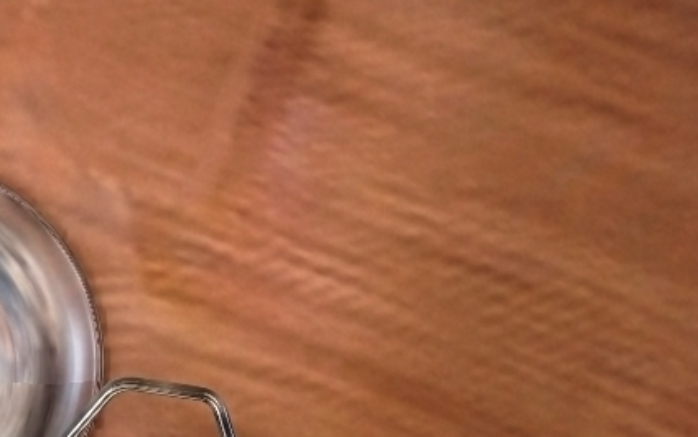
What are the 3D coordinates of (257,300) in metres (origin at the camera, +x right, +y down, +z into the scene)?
(-0.021, 0.019, 0.159)

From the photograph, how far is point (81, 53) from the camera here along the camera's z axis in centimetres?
15.5

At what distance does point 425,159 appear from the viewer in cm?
16.2

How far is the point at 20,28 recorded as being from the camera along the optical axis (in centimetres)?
15.4

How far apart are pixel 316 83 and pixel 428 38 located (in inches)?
1.05

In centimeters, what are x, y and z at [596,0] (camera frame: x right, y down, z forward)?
(5.4, -4.8, 16.5)

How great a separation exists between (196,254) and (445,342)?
6.0cm

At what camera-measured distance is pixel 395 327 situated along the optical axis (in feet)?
0.532

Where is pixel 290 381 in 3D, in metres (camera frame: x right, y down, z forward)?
(-0.013, 0.038, 0.160)

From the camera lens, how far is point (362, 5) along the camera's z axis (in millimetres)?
160

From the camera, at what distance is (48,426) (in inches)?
5.80

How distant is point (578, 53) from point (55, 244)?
124mm

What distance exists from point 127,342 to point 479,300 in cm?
8.1

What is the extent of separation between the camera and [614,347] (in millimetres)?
167

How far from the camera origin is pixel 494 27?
0.535 feet

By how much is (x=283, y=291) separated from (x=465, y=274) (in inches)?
1.63

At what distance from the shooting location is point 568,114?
0.540 feet

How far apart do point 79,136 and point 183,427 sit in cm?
7.1
